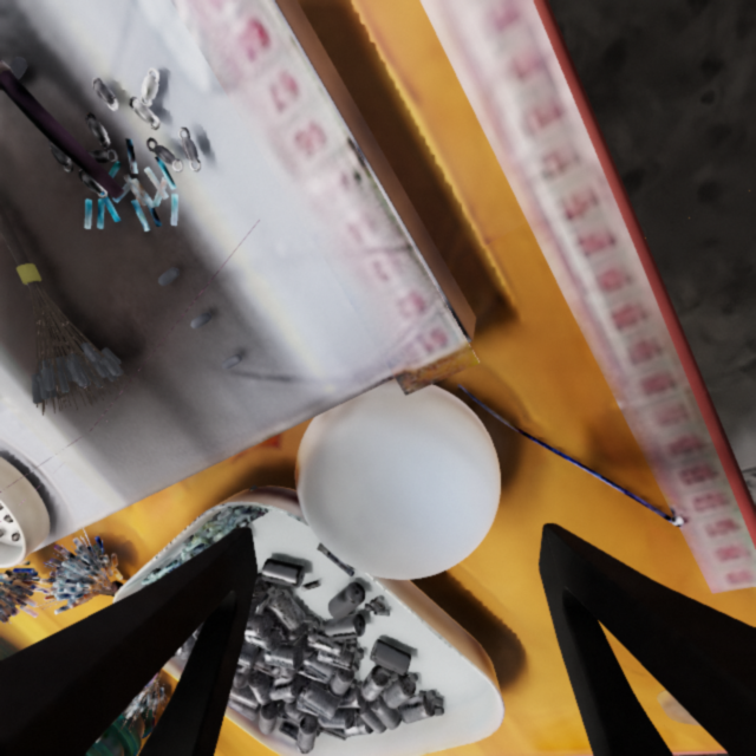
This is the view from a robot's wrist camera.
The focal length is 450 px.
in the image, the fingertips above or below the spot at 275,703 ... above
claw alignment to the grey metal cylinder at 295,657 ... 3.9 centimeters left / 9.3 centimeters down
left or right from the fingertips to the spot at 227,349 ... left
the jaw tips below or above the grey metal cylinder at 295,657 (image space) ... above
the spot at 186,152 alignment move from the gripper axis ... 4.5 centimeters left / 8.9 centimeters up
